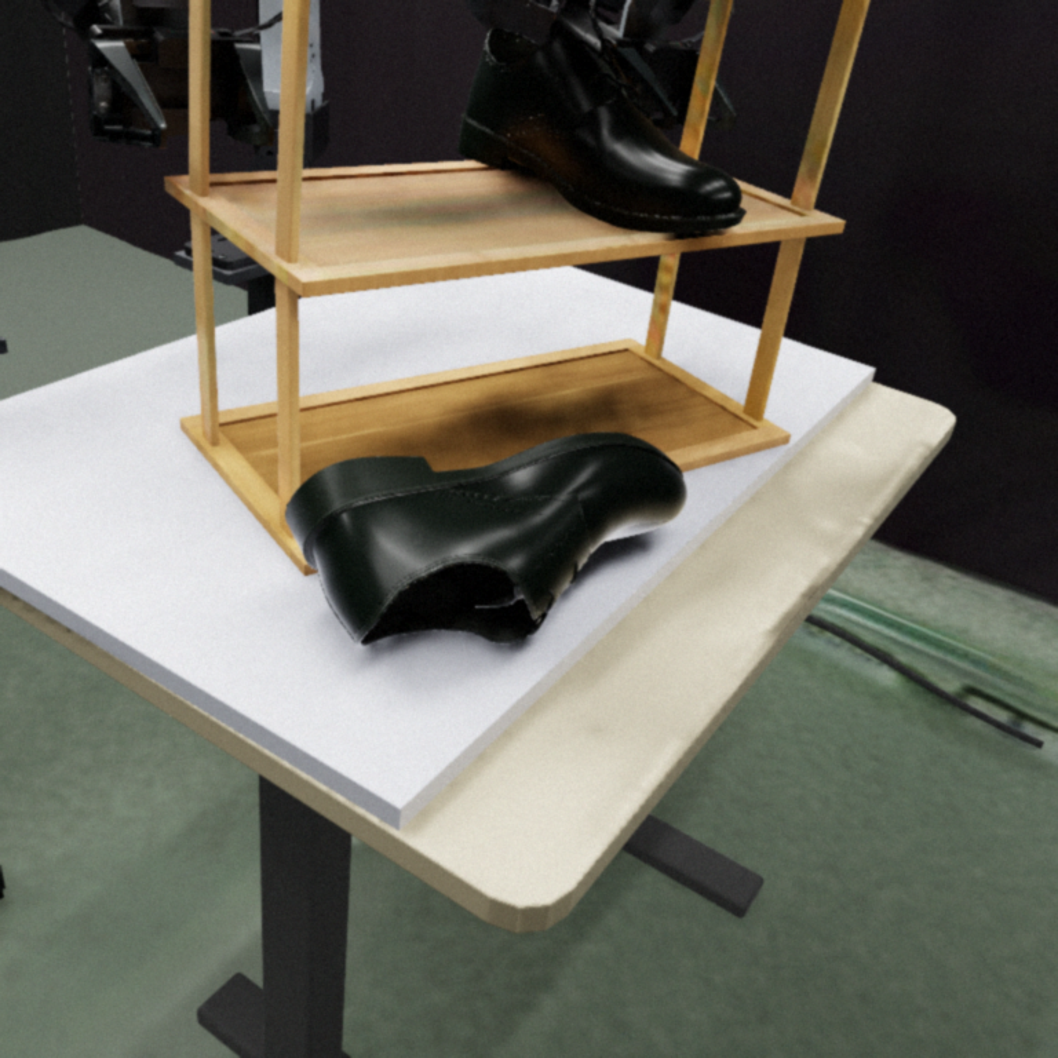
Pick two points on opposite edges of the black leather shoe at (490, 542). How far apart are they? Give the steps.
Real span ≈ 11.0 cm
Endpoints: (482, 467), (501, 644)
Apparent span = √((501 − 482)² + (644 − 467)²) = 178 px
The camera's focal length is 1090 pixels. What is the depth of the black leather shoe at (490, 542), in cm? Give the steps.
Distance from the camera = focal length × real span / apparent span = 1090 × 11.0 / 178 = 67.4 cm
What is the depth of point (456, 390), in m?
0.959
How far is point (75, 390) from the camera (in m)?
0.890
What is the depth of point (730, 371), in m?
1.087
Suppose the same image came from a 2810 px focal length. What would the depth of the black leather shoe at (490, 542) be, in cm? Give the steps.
Distance from the camera = focal length × real span / apparent span = 2810 × 11.0 / 178 = 173.7 cm
